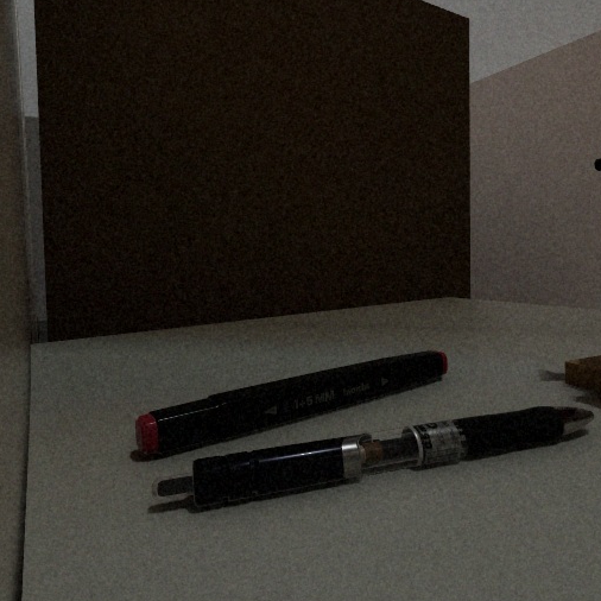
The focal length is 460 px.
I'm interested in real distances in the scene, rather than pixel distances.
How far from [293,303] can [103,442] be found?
539 millimetres

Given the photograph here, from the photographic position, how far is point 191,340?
1.284ft

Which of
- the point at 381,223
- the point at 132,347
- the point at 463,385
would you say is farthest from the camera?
the point at 381,223

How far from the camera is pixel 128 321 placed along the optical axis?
59.3 centimetres

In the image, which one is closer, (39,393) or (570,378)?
(570,378)

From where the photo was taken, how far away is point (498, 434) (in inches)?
6.00

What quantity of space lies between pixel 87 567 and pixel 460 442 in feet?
0.35

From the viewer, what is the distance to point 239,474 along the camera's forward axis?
0.433ft

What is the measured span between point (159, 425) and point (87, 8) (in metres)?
0.57

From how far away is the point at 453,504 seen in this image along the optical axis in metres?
0.13

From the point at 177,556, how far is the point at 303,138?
2.173 feet

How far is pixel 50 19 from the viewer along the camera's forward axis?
1.691 feet

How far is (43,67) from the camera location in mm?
517

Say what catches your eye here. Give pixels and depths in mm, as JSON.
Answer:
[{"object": "black marker pen", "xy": [331, 388], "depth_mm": 201}]

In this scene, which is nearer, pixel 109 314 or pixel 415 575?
pixel 415 575

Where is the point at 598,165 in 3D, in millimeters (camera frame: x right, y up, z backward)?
(149, 67, -221)

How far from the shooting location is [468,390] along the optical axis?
22.4 cm

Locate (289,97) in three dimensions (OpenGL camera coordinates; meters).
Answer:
(-0.017, 0.305, -0.678)
